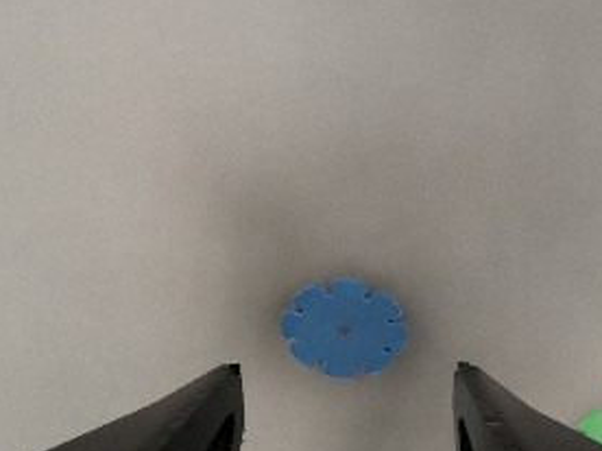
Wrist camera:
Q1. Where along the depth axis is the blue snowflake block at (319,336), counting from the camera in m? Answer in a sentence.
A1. The depth at the blue snowflake block at (319,336) is 0.190 metres.

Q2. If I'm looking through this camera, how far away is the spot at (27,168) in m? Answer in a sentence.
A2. The camera sees the spot at (27,168) at a depth of 0.176 metres.

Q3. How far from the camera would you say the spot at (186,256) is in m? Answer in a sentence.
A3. Relative to the camera, the spot at (186,256) sits at a depth of 0.184 metres.

